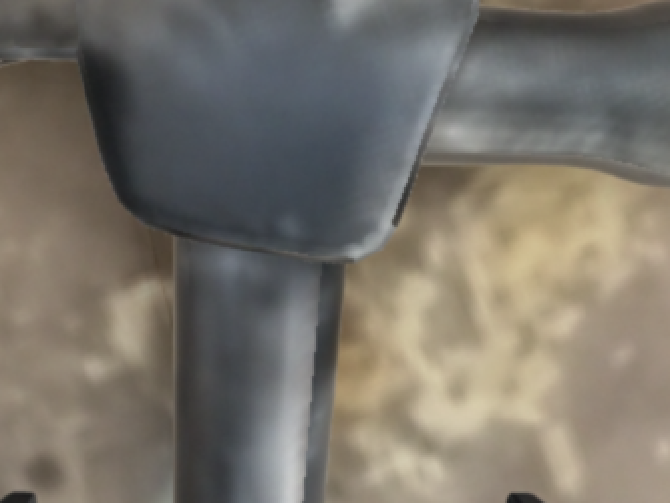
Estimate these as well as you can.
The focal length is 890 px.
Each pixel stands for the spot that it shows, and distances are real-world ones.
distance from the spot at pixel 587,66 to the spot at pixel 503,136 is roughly 1 centimeter
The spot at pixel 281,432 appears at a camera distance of 11 centimeters.
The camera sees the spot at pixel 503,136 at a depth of 10 centimeters.
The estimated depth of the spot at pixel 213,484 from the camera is 11 centimeters.
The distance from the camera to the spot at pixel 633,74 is 10 centimeters.
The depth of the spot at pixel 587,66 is 10 centimeters.
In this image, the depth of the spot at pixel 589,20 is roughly 10 centimeters.
